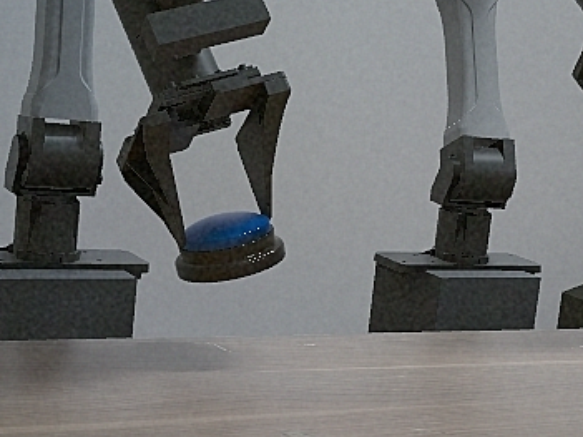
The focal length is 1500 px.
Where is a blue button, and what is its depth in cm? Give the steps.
Position in the image: (238, 245)
Edge pixels: (178, 256), (278, 236)
Size in pixels = √((278 − 178)² + (256 − 236)²) = 102 px
Real size ≈ 8.2 cm
Distance from the camera = focal length × real size ÷ size in pixels = 1500 × 8.2 ÷ 102 = 120.6 cm
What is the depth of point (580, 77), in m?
1.427
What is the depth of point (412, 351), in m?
1.308
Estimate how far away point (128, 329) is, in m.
1.482
